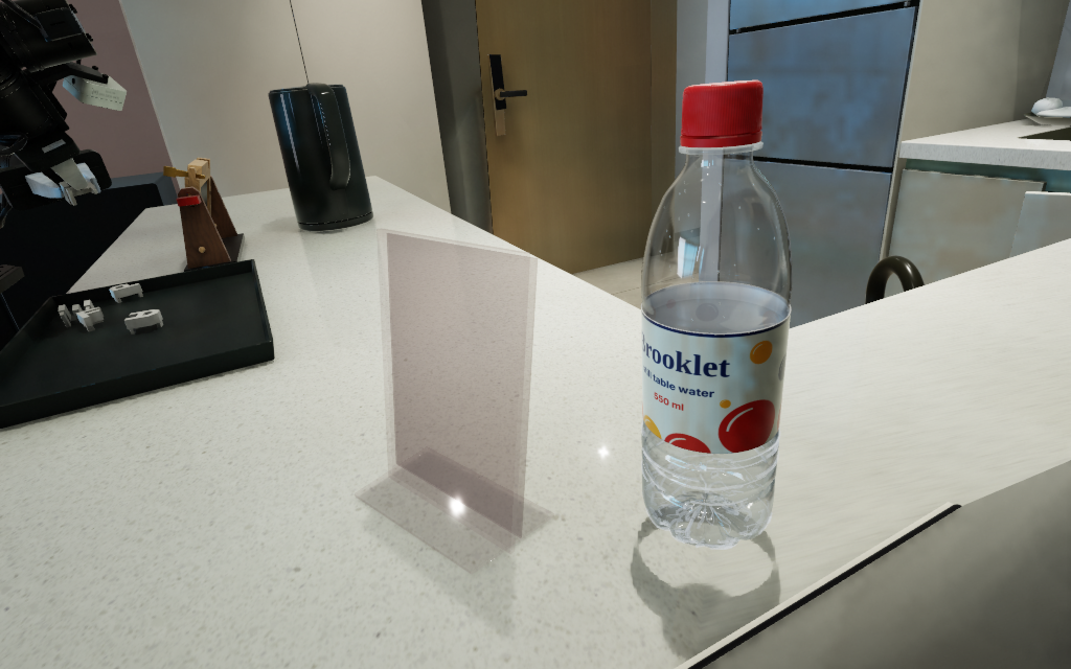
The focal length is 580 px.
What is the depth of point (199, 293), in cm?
73.7
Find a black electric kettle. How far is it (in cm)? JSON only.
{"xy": [323, 188], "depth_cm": 101.0}
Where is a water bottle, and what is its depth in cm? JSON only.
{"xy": [709, 390], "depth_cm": 23.9}
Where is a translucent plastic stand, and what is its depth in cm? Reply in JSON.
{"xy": [433, 289], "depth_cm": 27.6}
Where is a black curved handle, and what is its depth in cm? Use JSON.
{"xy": [876, 286], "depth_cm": 69.0}
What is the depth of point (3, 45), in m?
0.527
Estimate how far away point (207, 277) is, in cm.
78.8
